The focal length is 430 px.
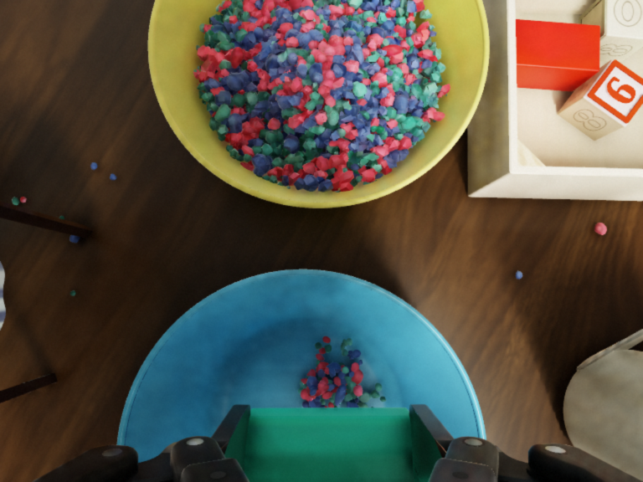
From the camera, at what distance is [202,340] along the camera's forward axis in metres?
0.231

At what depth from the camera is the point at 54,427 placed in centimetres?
26.8

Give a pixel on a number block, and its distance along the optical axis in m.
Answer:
(603, 100), 0.252 m

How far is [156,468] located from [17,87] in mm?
291

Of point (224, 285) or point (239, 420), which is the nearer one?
point (239, 420)

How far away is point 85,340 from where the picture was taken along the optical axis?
0.895 feet

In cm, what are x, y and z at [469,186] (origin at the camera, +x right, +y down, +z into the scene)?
(9.6, -3.6, 27.9)

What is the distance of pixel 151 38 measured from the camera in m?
0.220

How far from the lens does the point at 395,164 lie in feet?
0.774

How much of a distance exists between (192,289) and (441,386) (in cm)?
16.1

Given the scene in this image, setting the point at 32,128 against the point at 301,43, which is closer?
the point at 301,43

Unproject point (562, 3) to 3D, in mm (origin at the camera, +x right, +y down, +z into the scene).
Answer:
(157, -155, 279)

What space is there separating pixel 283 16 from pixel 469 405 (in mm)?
233

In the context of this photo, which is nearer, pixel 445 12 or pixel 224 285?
pixel 445 12

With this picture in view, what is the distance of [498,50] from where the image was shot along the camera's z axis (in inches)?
9.39

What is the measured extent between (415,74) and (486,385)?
0.644 feet

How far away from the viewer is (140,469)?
107 mm

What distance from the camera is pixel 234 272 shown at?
0.909ft
